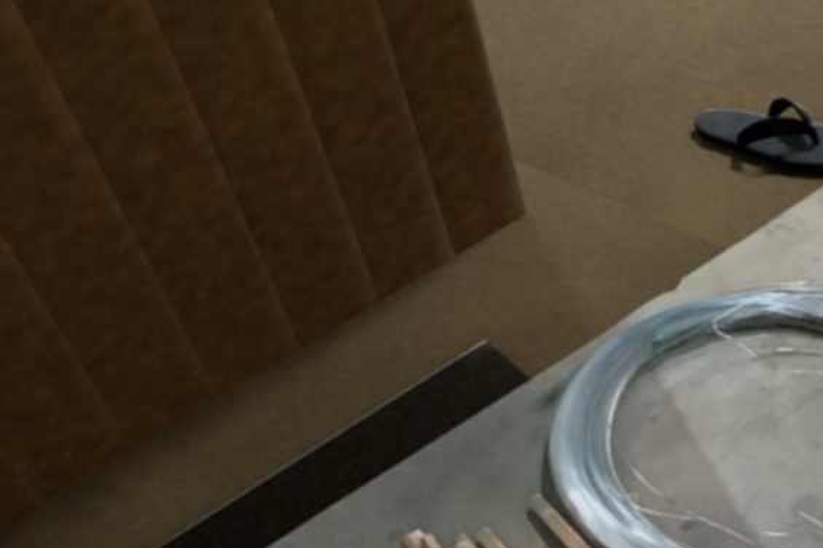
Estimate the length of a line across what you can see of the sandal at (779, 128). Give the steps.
Real size ≈ 10.3 cm
Edges: (767, 163), (789, 100)
Size in the image = √((789 - 767)² + (163 - 100)²) = 67 px
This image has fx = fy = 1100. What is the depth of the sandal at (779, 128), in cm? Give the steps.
Distance from the camera = focal length × real size / size in the image = 1100 × 10.3 / 67 = 169.1 cm
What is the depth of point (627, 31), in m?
2.144
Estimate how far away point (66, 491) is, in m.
1.530
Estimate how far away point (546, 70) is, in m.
2.105
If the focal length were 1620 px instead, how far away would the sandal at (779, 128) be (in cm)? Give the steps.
Distance from the camera = focal length × real size / size in the image = 1620 × 10.3 / 67 = 249.0 cm
